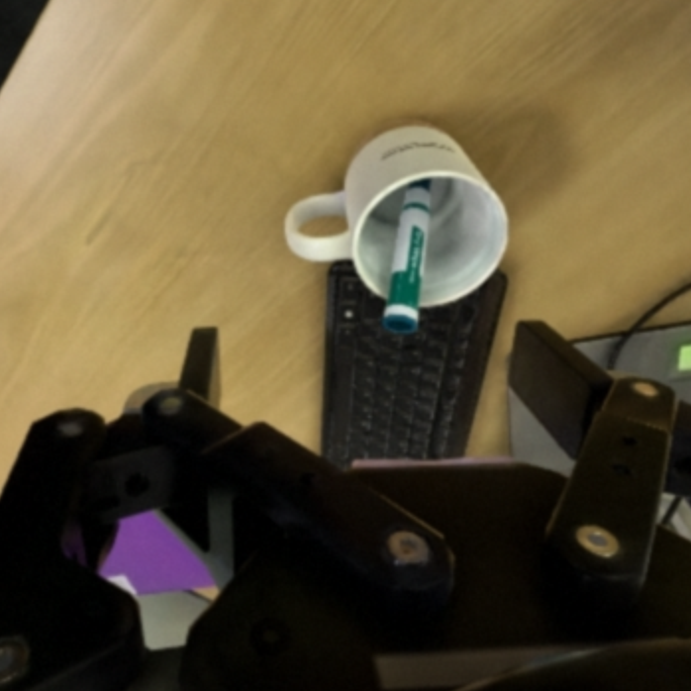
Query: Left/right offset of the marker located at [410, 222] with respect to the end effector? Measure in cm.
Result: right: 6.6 cm
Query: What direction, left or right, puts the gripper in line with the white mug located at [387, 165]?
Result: right
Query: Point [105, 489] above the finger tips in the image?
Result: no
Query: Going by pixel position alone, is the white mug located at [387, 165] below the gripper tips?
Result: no
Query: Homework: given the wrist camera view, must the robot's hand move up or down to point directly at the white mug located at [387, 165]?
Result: up
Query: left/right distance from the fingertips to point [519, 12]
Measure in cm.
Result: right: 13.9 cm
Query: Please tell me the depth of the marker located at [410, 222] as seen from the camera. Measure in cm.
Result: roughly 34.4 cm
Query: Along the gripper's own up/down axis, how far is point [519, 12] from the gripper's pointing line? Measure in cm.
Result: up: 11.3 cm
